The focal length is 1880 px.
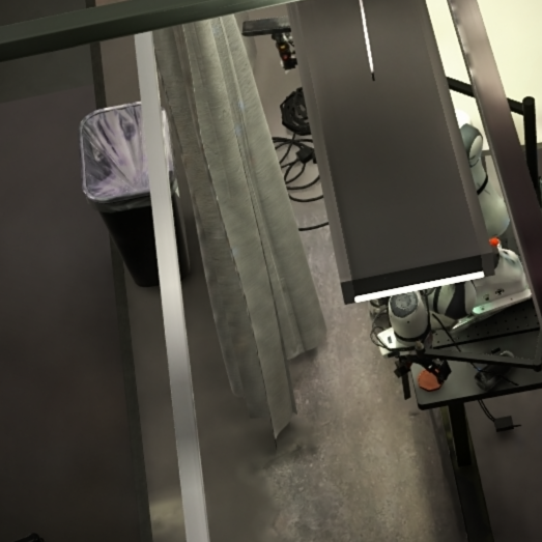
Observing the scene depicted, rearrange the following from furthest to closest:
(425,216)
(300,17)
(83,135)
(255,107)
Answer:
(83,135), (255,107), (300,17), (425,216)

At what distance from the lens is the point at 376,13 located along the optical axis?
9.792 feet

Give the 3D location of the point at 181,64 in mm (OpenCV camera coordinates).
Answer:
(-213, -494, 4488)

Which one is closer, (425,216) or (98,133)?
(425,216)

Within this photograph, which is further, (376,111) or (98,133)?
(98,133)

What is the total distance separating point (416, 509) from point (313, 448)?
383 millimetres

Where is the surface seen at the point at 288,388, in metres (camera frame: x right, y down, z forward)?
(0.052, 0.348, 5.580)

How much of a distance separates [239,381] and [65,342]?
0.68 metres

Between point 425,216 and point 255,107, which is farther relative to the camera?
point 255,107

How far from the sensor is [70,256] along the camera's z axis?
6.27 m

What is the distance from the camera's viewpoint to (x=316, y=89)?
9.518 ft

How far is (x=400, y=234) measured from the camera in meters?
2.69

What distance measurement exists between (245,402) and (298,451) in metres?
0.26

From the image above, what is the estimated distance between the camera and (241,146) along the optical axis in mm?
5073

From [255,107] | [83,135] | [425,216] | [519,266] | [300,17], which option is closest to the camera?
[425,216]

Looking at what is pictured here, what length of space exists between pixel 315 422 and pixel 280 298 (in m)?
0.41

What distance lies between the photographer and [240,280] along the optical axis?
5.01 metres

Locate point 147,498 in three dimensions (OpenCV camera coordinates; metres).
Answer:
(-0.369, 0.681, 5.612)

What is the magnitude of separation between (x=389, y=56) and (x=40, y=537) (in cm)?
302.9

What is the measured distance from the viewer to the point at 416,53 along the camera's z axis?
9.568 ft

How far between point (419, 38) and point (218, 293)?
2463mm

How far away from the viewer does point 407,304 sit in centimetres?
434.1

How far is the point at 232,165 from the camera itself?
4797 mm
